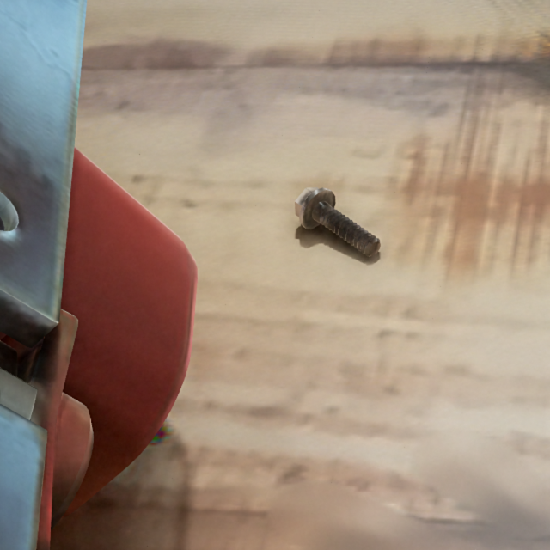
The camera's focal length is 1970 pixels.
I need to know if the bolt at (x=308, y=210) is closer than 1000 mm to the camera.
Yes.
Is the point at (x=261, y=434) at less than 300 mm from the camera?
No.
Depth comparison between the point at (x=532, y=314) and the point at (x=82, y=394): which is farther?
The point at (x=532, y=314).
